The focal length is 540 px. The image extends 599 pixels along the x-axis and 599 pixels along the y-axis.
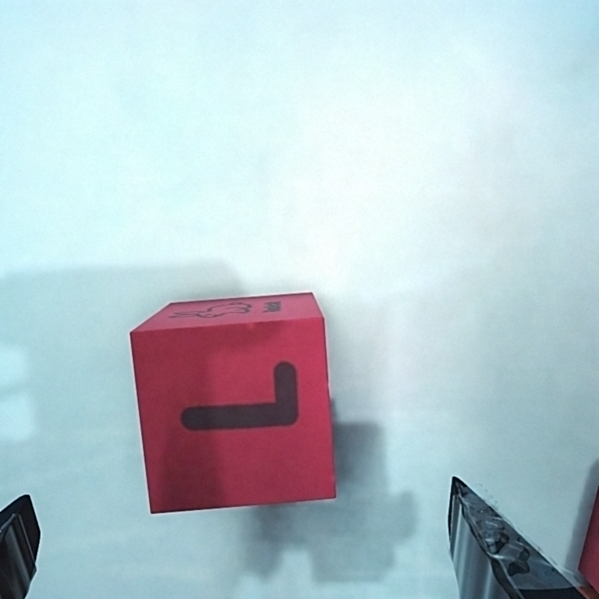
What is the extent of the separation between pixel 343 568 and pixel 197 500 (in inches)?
3.41

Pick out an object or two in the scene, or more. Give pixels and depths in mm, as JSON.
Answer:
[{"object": "red letter block", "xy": [257, 414], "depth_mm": 140}]

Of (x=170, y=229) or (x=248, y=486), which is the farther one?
(x=170, y=229)

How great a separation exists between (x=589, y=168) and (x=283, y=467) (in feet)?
0.46

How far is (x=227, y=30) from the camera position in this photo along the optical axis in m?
0.17

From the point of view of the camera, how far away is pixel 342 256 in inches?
7.30

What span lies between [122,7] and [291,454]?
0.481 feet

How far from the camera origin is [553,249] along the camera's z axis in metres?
0.19

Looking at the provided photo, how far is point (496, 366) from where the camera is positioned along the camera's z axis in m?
0.19

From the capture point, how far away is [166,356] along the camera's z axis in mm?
138

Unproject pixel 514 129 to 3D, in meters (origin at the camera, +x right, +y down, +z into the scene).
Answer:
(0.072, -0.057, 0.181)

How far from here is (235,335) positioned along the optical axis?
0.451 feet

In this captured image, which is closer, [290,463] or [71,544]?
[290,463]

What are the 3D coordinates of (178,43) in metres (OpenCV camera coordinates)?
(-0.039, -0.082, 0.174)

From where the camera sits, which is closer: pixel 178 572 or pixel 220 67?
pixel 220 67

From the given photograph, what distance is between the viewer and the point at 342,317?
18.9 centimetres

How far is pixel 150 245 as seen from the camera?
183 mm

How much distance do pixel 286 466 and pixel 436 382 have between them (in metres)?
0.07
